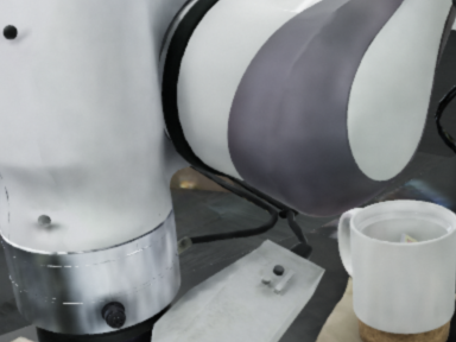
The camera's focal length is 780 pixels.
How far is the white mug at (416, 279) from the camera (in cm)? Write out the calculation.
Real size ≈ 8.4 cm
Edges: (352, 279), (455, 279)
Apparent size = 455 − 352 = 103 px
Depth = focal length × real size ÷ apparent size = 780 × 8.4 ÷ 103 = 63.6 cm
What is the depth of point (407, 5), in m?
0.341
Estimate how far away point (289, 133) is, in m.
0.328
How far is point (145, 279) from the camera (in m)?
0.385
